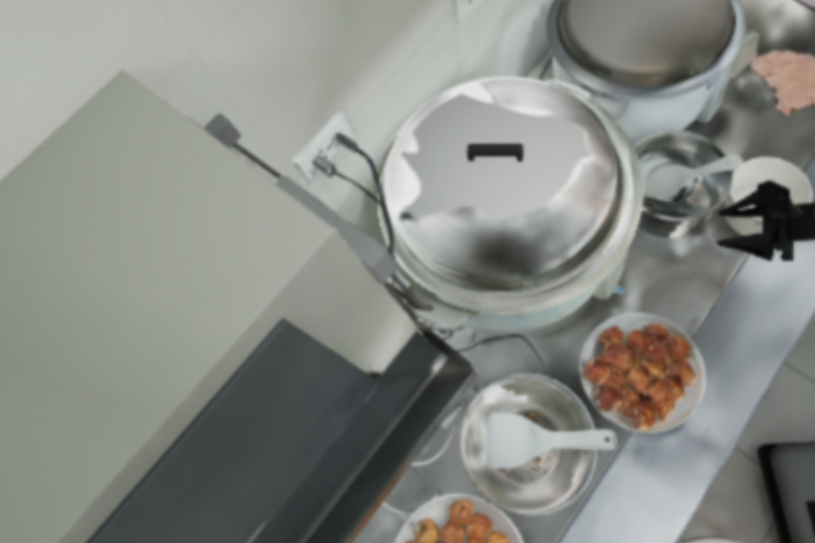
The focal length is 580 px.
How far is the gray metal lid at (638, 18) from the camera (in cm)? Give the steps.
Actual size ≈ 32.5 cm
Opposite edges: (556, 18), (735, 18)
Size in pixels = 735 - 556 = 179 px
Depth = focal length * actual size / size in pixels = 580 * 32.5 / 179 = 105.3 cm
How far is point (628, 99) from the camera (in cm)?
110.2
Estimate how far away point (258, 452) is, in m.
0.57
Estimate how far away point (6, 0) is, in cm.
50.4
